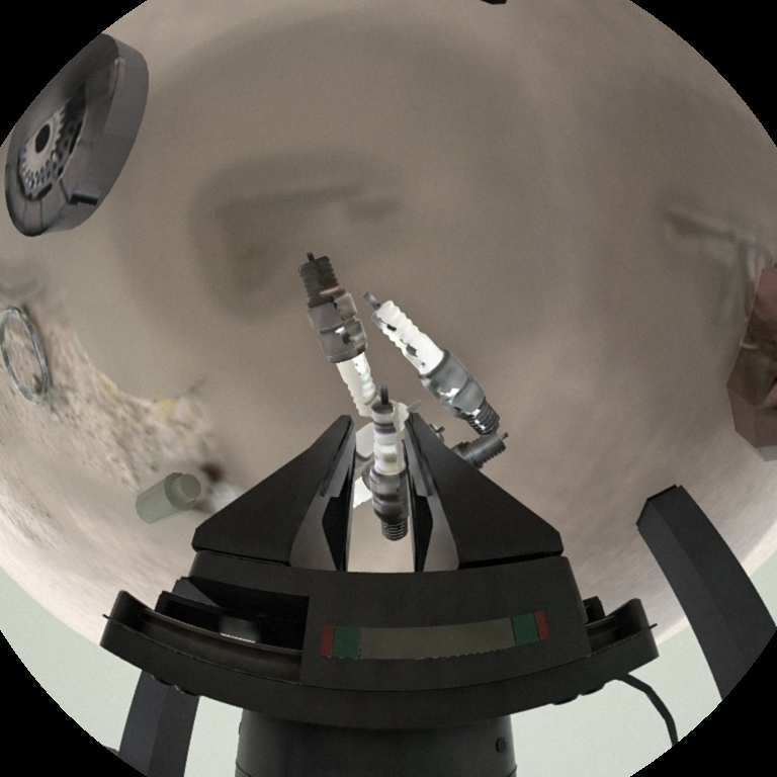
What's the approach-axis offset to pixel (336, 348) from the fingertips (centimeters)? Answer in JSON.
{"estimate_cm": 0.9}
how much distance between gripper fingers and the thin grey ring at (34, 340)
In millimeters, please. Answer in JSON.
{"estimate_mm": 252}
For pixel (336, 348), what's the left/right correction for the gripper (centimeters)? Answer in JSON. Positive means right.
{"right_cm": -1.7}
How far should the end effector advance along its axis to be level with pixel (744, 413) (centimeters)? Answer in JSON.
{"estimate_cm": 0.8}
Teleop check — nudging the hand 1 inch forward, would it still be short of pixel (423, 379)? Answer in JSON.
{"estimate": false}
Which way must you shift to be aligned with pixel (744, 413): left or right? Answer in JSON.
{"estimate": "right"}
